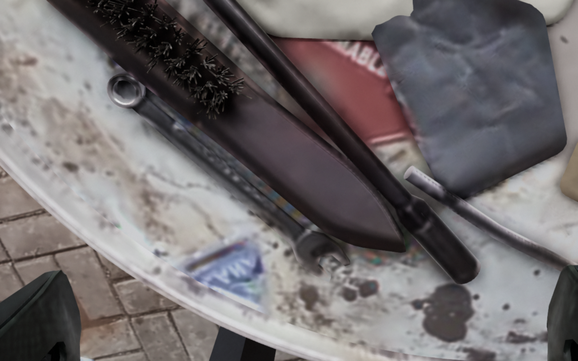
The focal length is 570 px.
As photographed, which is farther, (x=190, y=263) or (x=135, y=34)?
(x=190, y=263)

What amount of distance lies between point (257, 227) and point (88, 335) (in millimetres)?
1321

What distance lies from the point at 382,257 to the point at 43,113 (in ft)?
0.576

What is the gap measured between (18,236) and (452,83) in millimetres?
1312

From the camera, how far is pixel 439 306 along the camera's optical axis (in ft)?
0.953

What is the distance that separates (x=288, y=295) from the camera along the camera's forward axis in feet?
0.972

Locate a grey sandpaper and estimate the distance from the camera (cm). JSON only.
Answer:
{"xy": [448, 91], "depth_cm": 23.9}

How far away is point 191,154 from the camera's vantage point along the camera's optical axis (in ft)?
0.860

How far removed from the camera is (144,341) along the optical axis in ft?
4.743

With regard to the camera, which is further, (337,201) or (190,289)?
(190,289)

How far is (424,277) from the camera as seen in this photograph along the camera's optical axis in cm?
28.4

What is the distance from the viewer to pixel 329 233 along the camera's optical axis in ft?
0.866

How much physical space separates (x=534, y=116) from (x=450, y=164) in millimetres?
39

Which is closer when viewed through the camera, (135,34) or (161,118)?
(135,34)

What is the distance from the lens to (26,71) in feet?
0.852

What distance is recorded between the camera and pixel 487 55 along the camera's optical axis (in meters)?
0.232

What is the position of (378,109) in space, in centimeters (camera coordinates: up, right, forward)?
(3.1, 3.9, 25.1)

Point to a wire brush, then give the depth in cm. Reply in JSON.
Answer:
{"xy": [258, 143], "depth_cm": 24.9}

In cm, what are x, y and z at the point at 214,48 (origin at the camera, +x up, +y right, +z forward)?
(5.6, -3.2, 24.3)

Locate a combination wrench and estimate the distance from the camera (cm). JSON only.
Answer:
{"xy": [301, 239], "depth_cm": 27.7}
